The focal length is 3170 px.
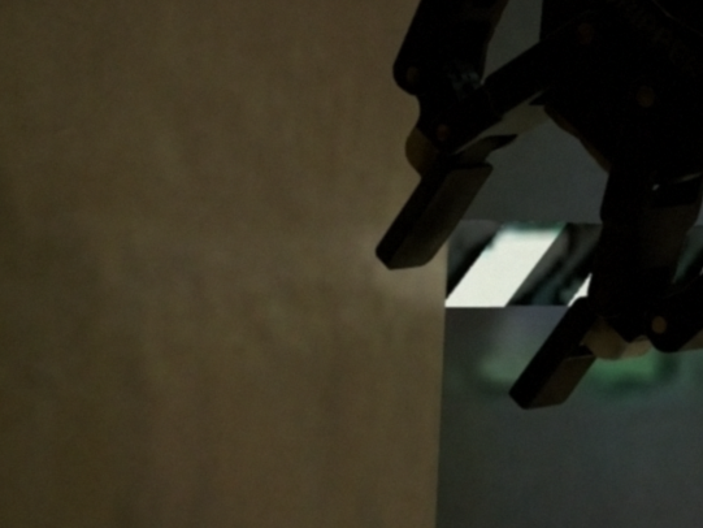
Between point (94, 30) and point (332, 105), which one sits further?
point (332, 105)

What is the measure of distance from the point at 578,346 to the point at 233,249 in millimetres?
459

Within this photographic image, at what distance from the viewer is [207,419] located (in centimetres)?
130.3

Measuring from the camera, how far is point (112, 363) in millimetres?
1153

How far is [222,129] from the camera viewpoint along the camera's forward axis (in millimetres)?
1299

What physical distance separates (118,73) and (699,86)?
1.148 feet

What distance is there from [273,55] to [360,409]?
0.30m

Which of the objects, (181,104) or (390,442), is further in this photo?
(390,442)

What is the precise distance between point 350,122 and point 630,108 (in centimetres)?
72.1

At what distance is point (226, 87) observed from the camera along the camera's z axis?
4.268 ft

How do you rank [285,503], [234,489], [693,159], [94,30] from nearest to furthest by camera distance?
[693,159], [94,30], [234,489], [285,503]

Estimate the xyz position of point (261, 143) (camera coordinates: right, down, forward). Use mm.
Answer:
(-39, -52, 1370)

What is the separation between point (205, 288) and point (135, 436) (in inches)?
4.39

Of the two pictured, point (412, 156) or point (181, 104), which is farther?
point (181, 104)

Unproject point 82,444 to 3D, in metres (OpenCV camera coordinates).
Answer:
(-0.095, 0.064, 1.121)

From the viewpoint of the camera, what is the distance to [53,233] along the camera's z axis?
107.0cm

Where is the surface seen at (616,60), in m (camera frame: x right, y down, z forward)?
(0.071, -0.055, 0.851)

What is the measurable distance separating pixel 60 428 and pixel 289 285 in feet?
1.18

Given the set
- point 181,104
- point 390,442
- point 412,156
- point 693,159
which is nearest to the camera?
point 693,159

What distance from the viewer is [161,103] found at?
1.20 metres

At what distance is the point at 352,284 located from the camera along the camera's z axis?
159.0cm

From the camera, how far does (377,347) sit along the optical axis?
65.63 inches

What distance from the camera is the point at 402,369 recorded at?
1.74 metres
